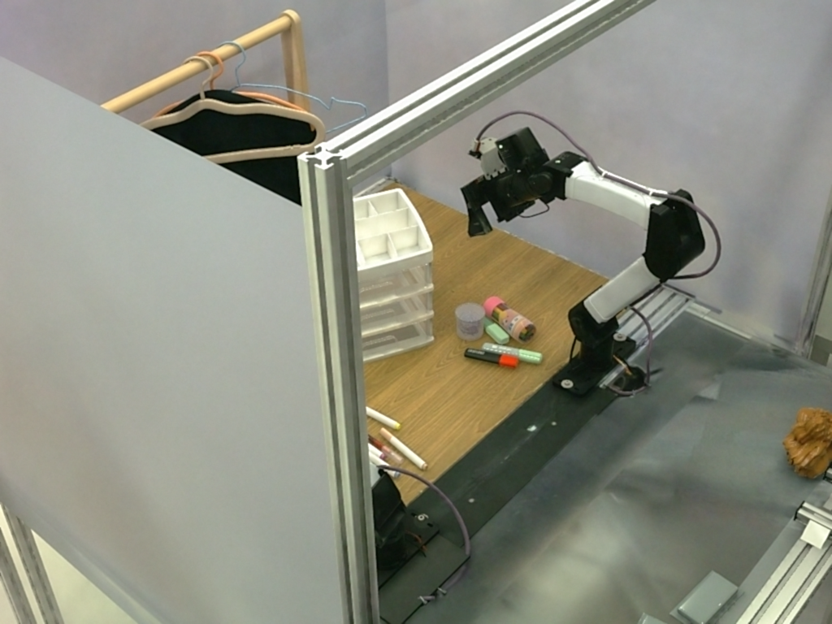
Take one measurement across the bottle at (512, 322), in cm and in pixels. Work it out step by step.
Real size ~ 10.3 cm
Edge pixels: (494, 308), (533, 338)
Apparent size = sqrt((533 - 494)**2 + (338 - 308)**2) = 49 px
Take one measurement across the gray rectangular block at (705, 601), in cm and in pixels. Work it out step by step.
Real size ~ 6.1 cm
Edge pixels: (693, 589), (721, 617)
Apparent size = sqrt((721 - 693)**2 + (617 - 589)**2) = 40 px
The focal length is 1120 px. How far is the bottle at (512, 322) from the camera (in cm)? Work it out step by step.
Depth = focal length * real size / apparent size = 1120 * 10.3 / 49 = 235.4 cm
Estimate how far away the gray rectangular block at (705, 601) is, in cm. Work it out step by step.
Depth = focal length * real size / apparent size = 1120 * 6.1 / 40 = 170.8 cm
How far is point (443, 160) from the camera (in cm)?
262.1
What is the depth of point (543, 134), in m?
2.376
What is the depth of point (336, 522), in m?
1.122
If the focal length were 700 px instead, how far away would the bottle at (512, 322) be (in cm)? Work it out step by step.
Depth = focal length * real size / apparent size = 700 * 10.3 / 49 = 147.1 cm
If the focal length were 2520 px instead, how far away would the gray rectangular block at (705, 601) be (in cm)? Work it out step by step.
Depth = focal length * real size / apparent size = 2520 * 6.1 / 40 = 384.3 cm
